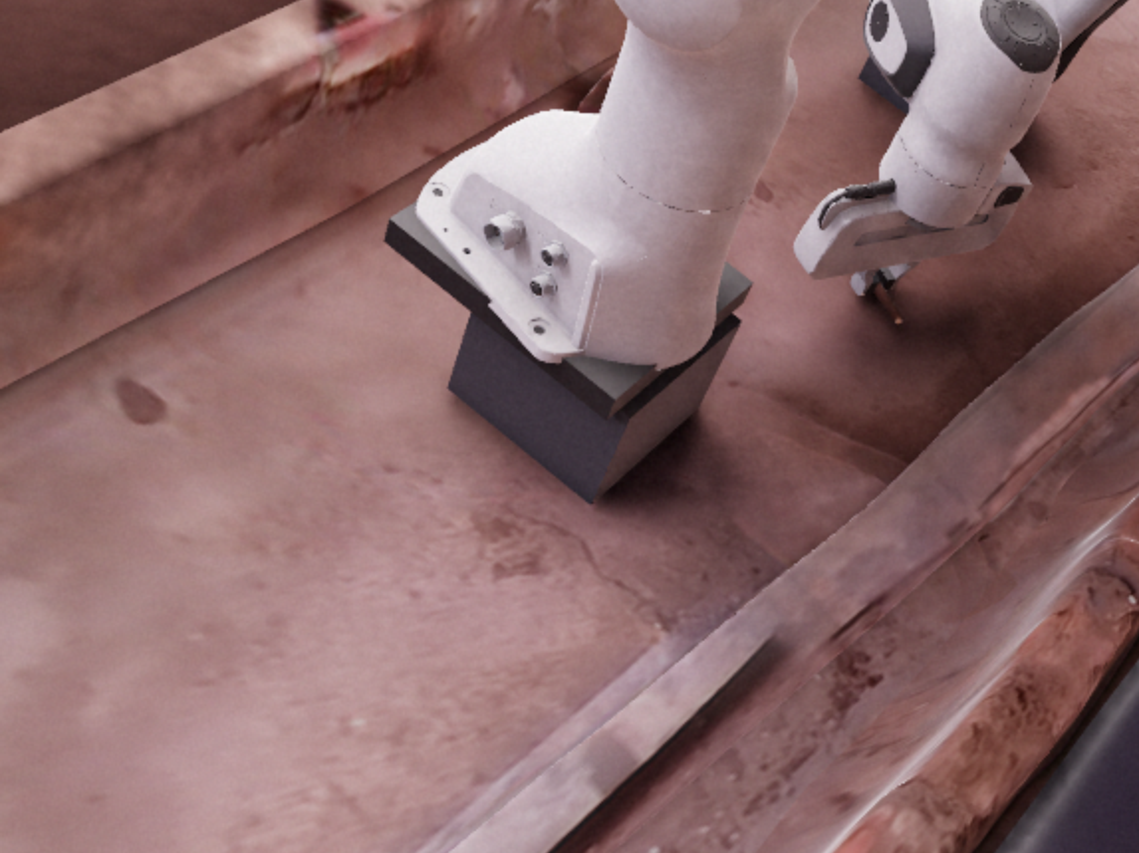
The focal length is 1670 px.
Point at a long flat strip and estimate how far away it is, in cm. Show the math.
Location: (840, 596)
Endpoints: (742, 607), (807, 680)
Size in the image = sqrt((807 - 742)^2 + (680 - 607)^2) = 98 px
Real size ≈ 6.9 cm
Distance from the camera = focal length * real size / size in the image = 1670 * 6.9 / 98 = 117.6 cm
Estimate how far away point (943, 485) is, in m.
1.326
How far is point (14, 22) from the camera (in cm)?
131.5
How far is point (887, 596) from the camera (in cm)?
124.2
